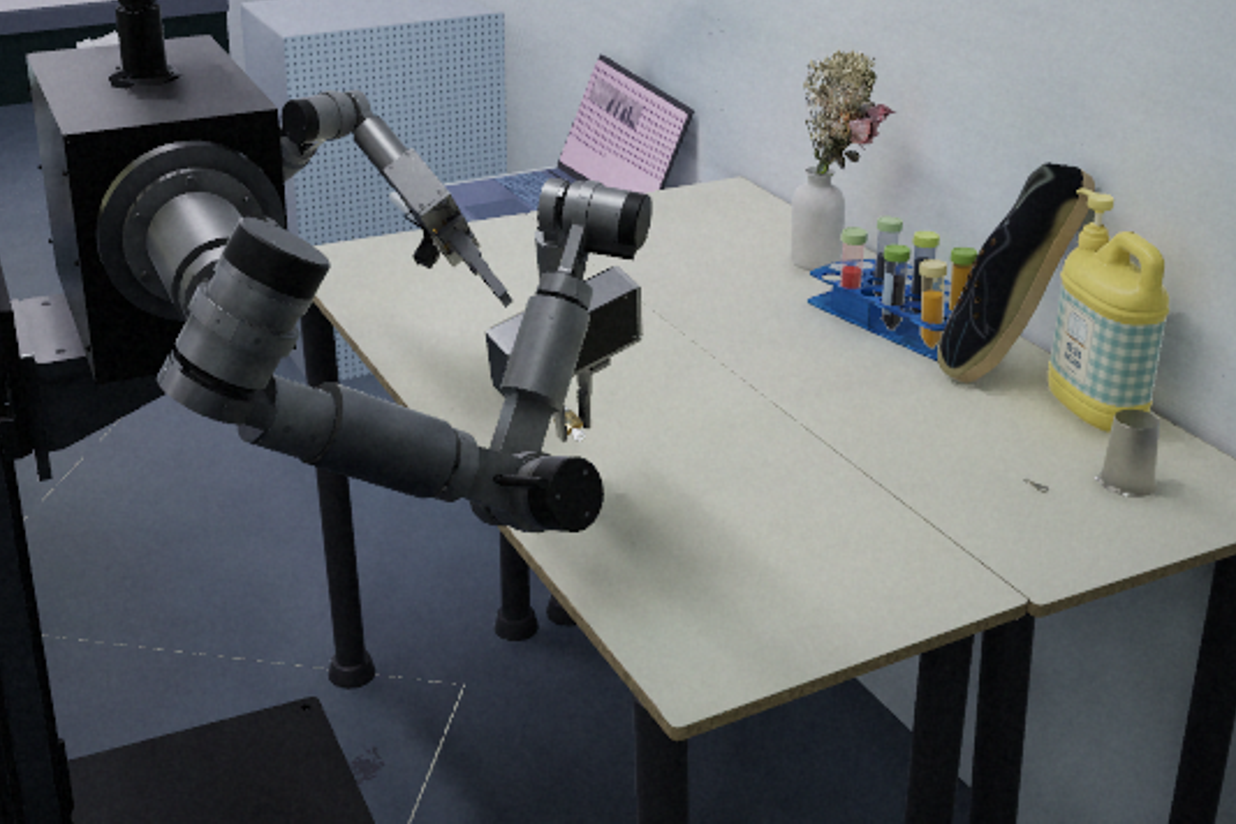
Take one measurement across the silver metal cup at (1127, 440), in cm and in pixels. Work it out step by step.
Physical size ≈ 9.1 cm
Edge pixels: (1125, 495), (1129, 410)
Size in pixels = √((1129 − 1125)² + (495 − 410)²) = 85 px
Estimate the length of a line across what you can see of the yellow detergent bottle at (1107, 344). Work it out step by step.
Physical size ≈ 22.9 cm
Edge pixels: (1097, 428), (1122, 231)
Size in pixels = √((1122 − 1097)² + (428 − 231)²) = 199 px
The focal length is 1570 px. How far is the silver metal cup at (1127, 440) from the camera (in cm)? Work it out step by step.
Depth = focal length × physical size / size in pixels = 1570 × 9.1 / 85 = 168.1 cm
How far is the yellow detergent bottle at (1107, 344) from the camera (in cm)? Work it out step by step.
Depth = focal length × physical size / size in pixels = 1570 × 22.9 / 199 = 180.7 cm
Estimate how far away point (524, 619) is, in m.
2.693
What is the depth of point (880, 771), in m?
2.381
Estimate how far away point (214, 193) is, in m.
1.297
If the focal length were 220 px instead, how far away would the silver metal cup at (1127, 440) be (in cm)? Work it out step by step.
Depth = focal length × physical size / size in pixels = 220 × 9.1 / 85 = 23.6 cm
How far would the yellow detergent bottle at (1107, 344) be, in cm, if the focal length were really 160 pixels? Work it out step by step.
Depth = focal length × physical size / size in pixels = 160 × 22.9 / 199 = 18.4 cm
